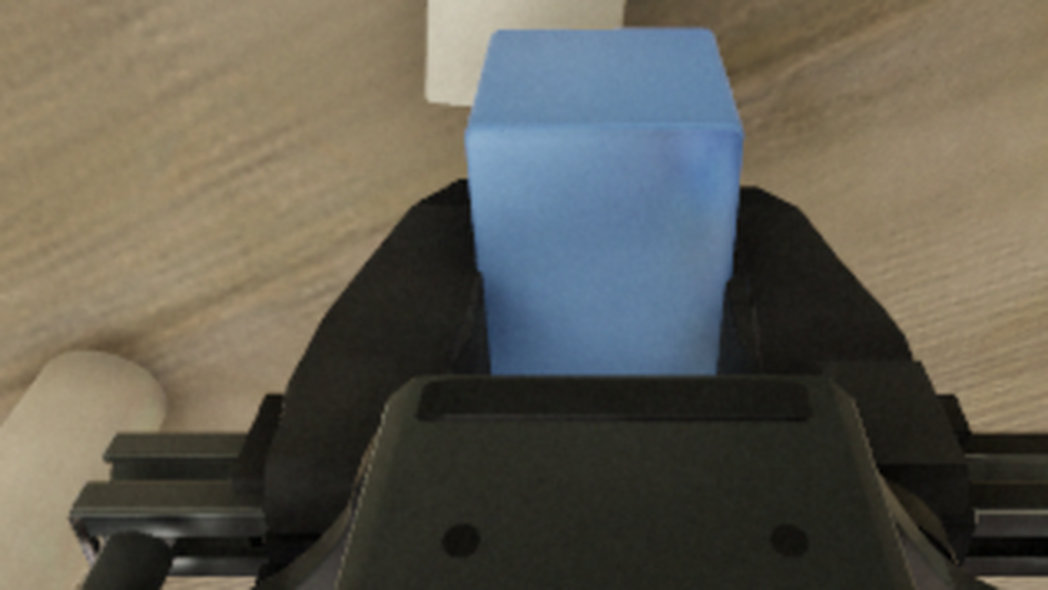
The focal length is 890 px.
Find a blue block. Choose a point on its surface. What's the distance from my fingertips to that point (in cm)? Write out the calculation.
Where the fingertips would meet: at (603, 256), depth ≈ 12.5 cm
Blue block: at (621, 197), depth ≈ 9.3 cm
Ahead = object depth - fingertip depth = 9.3 - 12.5 = -3.2 cm
Right of the fingertips ≈ 0.2 cm
Down from the fingertips ≈ -0.9 cm
Straight-line distance = √(ahead² + right² + down²) = √((-3.2)² + 0.2² + (-0.9)²) = 3.3 cm
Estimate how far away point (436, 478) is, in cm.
4.7
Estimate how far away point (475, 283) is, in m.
0.097
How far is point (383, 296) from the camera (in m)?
0.094
